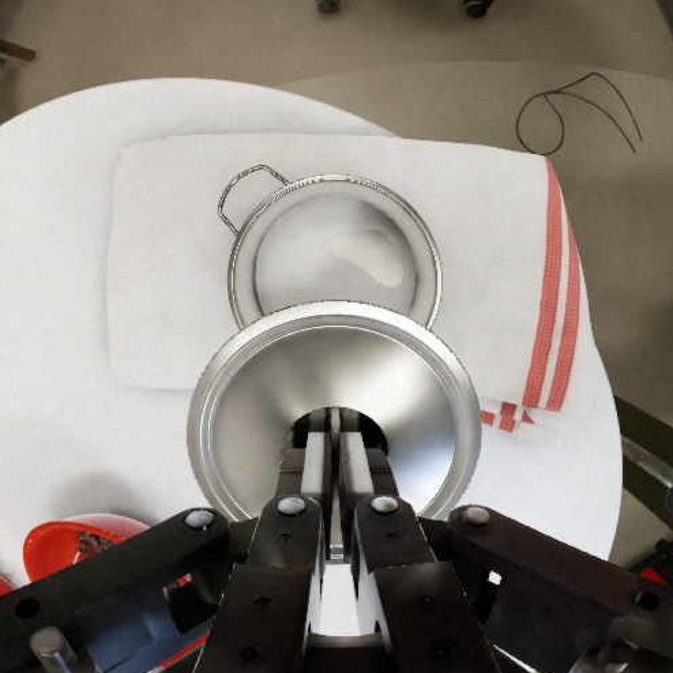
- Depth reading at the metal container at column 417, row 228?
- roughly 0.170 metres
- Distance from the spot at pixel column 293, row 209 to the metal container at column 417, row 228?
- roughly 0.069 metres
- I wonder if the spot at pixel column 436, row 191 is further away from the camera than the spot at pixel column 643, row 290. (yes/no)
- no
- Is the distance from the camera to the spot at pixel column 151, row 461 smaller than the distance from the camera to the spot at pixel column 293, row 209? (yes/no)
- no
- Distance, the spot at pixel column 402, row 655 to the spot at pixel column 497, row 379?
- roughly 0.193 metres
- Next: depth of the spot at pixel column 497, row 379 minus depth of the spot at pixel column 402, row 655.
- roughly 0.174 metres
